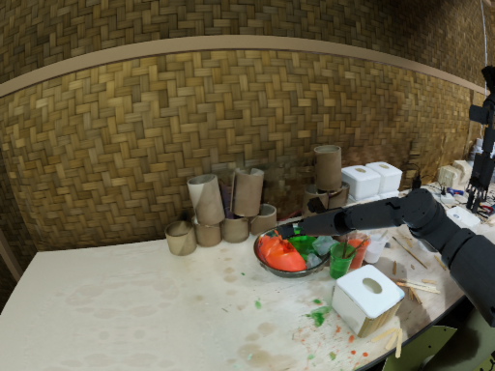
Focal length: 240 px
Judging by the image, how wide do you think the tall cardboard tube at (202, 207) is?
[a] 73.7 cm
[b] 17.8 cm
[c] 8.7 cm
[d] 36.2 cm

[c]

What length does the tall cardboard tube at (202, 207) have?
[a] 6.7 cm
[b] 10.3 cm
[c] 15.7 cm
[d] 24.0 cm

[c]

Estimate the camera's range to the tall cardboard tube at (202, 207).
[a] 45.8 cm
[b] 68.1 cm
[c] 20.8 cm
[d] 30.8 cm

[b]

